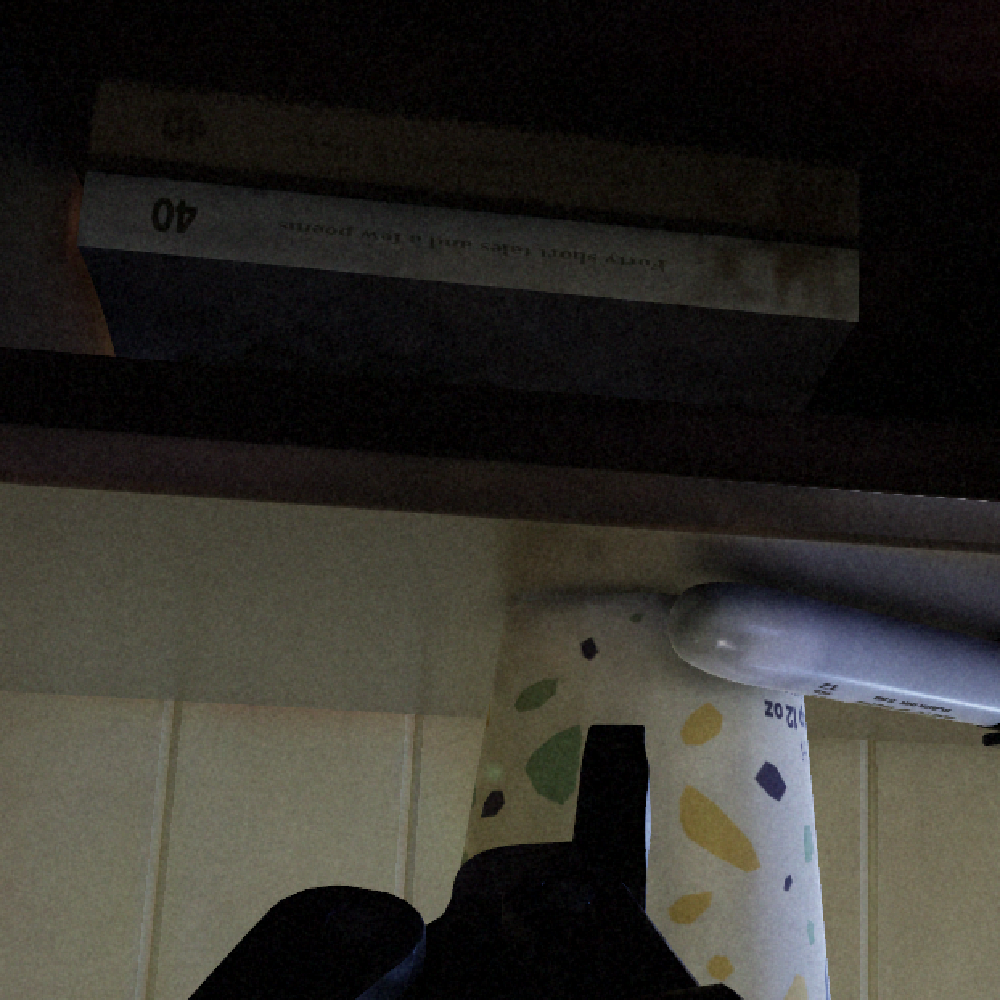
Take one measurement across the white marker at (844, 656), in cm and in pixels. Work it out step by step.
Real size ≈ 1.8 cm
Edge pixels: (835, 700), (856, 607)
Size in pixels = √((856 - 835)² + (700 - 607)²) = 95 px
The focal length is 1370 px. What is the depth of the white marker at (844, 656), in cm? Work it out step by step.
Distance from the camera = focal length · real size / size in pixels = 1370 · 1.8 / 95 = 26.0 cm
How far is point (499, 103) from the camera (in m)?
0.311
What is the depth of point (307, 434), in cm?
20.2
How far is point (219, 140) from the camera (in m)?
0.332
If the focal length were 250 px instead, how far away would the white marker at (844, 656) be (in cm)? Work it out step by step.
Distance from the camera = focal length · real size / size in pixels = 250 · 1.8 / 95 = 4.7 cm
